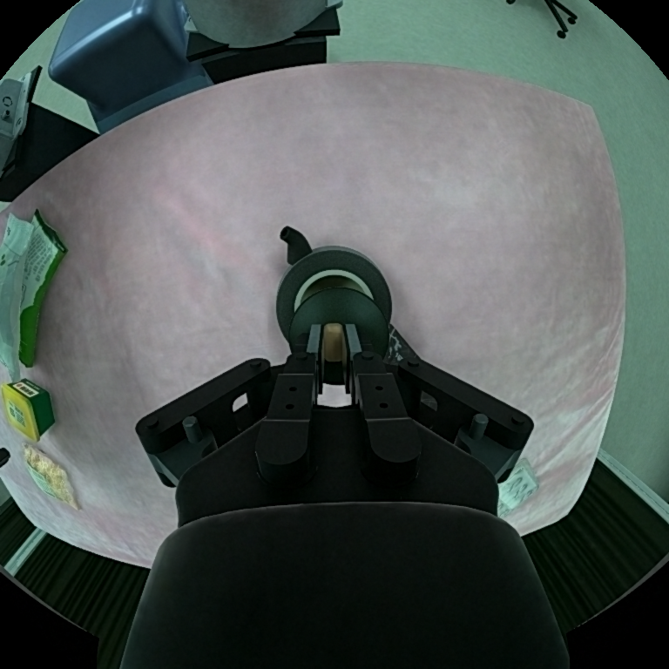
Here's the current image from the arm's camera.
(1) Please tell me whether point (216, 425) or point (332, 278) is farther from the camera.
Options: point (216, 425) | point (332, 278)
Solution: point (332, 278)
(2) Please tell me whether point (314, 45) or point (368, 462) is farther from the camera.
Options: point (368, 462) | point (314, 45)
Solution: point (314, 45)
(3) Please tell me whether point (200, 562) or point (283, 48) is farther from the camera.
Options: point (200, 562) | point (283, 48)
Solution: point (283, 48)
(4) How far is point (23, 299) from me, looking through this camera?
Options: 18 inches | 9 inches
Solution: 9 inches
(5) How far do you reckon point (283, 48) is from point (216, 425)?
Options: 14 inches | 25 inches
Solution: 14 inches
